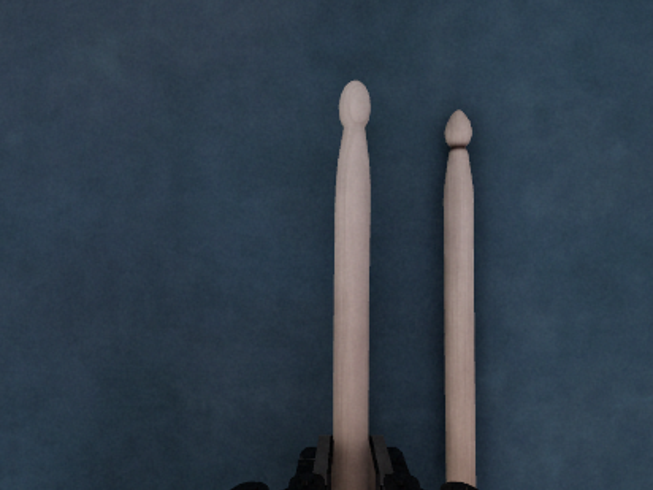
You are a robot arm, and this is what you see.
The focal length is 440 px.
Which of point 447,211 and point 344,248 is the camera farther from? Tell me briefly.
Answer:
Point 447,211 is the more distant one.
I need to know if point 457,322 is closer than 90 millimeters to the camera. (Y/N)
Answer:
N.
Give the depth of point 339,205 relative to the camera. [mm] Tell me briefly.
Answer:
Approximately 180 millimeters.
